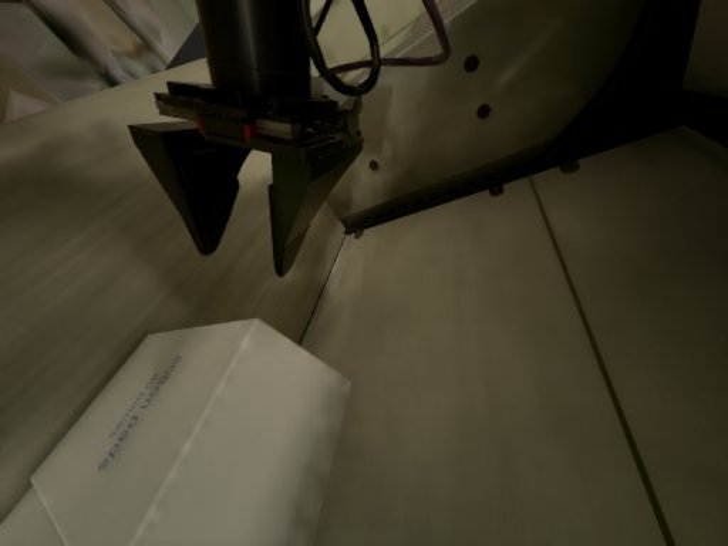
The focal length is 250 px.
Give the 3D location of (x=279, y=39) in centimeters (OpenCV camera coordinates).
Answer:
(-4.2, -11.6, 12.4)

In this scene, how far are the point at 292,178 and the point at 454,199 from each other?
30.1 cm

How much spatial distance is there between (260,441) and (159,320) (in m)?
0.164

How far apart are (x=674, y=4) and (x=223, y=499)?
1.471 ft

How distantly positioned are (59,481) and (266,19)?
9.85 inches

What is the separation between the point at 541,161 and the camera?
0.314m

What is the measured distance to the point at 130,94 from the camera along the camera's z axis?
0.226 metres

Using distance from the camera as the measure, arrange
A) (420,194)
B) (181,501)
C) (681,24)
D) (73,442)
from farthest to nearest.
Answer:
(420,194) > (681,24) > (73,442) > (181,501)

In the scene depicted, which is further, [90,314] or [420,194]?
[420,194]

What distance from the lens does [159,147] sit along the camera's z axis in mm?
140

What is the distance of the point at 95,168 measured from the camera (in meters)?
0.198

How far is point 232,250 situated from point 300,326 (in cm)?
13.1

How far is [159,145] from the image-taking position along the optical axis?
0.139 metres

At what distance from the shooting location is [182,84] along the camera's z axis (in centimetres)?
13.0

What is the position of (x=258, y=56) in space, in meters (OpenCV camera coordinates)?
(-0.053, -0.108, 0.124)

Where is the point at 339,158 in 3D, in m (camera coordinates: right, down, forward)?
(-0.016, -0.072, 0.156)

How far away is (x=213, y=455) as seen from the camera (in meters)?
0.100

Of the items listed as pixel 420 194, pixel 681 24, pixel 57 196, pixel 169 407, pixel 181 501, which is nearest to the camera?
pixel 181 501

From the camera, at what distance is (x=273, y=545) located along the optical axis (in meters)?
0.113

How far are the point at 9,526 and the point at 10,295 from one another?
12.6cm

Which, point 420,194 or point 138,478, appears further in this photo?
point 420,194

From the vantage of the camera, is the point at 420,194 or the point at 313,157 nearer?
the point at 313,157

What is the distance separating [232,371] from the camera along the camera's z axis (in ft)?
0.367
